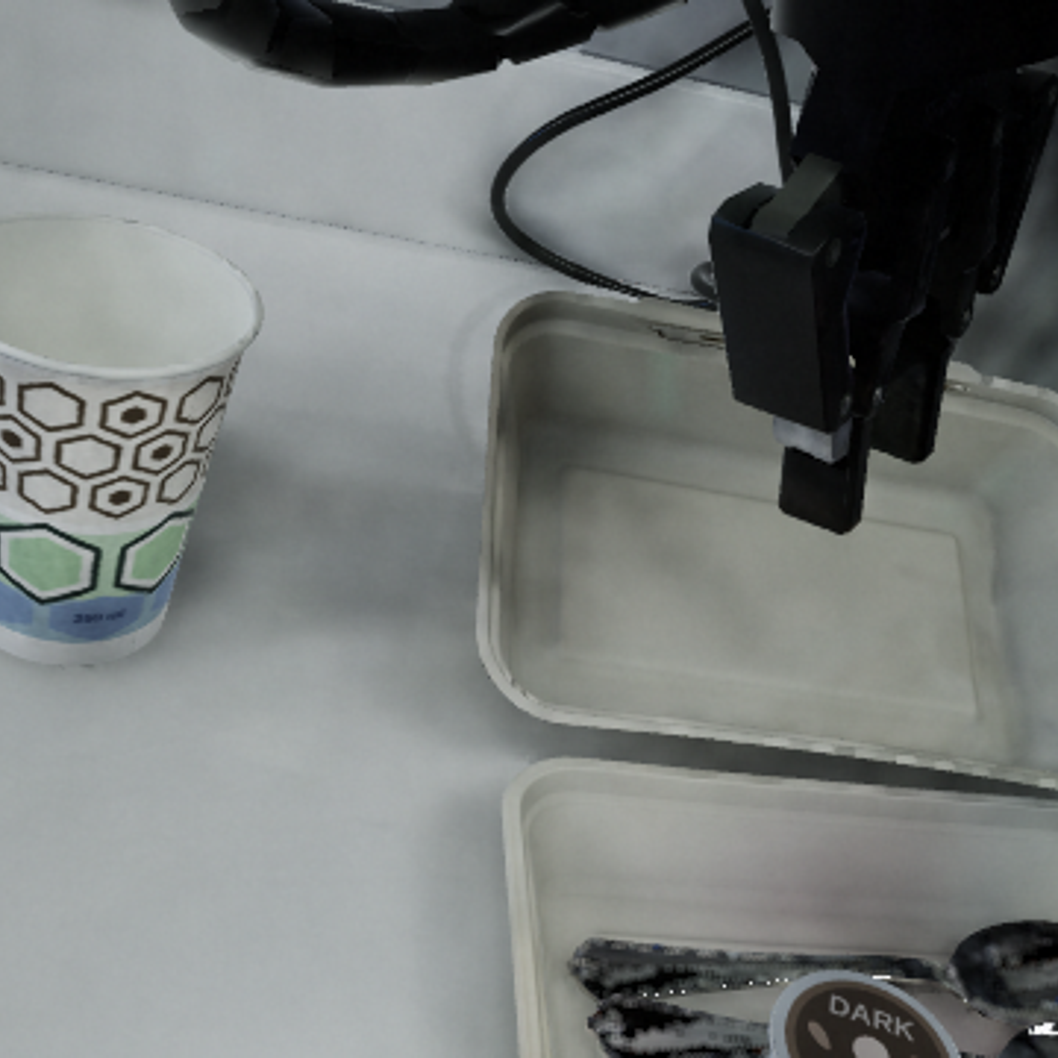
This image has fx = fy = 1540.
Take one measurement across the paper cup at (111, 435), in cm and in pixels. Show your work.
True size ~ 13.3 cm
Edge pixels: (82, 212), (140, 648)
Size in pixels = sqrt((140 - 82)**2 + (648 - 212)**2) = 440 px
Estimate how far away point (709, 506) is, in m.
0.561
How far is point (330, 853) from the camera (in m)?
0.434
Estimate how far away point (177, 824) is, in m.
0.427
